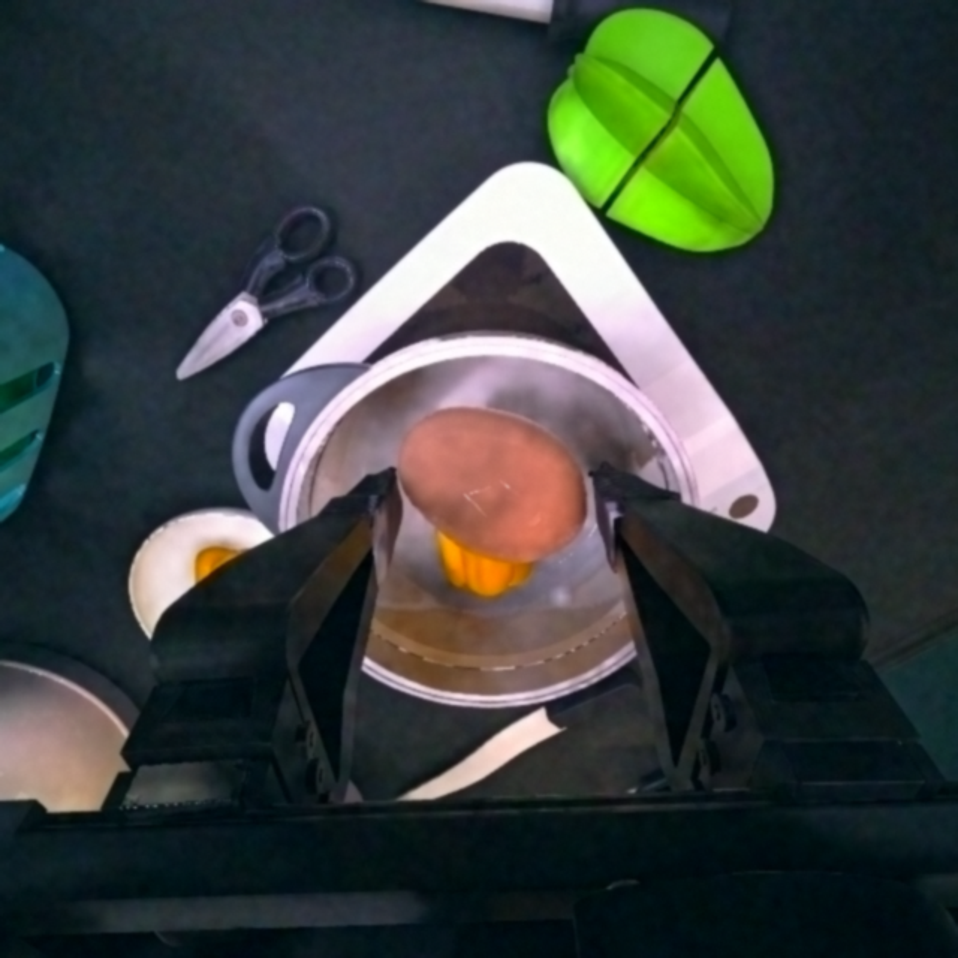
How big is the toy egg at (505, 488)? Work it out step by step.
Physical size ≈ 5.3 cm
Edge pixels: (398, 452), (586, 515)
Apparent size = √((586 − 398)² + (515 − 452)²) = 198 px
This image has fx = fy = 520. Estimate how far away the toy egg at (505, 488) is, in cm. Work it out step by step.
Depth = focal length × physical size ÷ apparent size = 520 × 5.3 ÷ 198 = 13.9 cm
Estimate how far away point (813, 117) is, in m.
0.183
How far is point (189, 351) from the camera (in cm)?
21.5
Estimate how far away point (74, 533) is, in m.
0.249
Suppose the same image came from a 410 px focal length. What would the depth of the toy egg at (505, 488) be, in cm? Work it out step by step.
Depth = focal length × physical size ÷ apparent size = 410 × 5.3 ÷ 198 = 11.0 cm
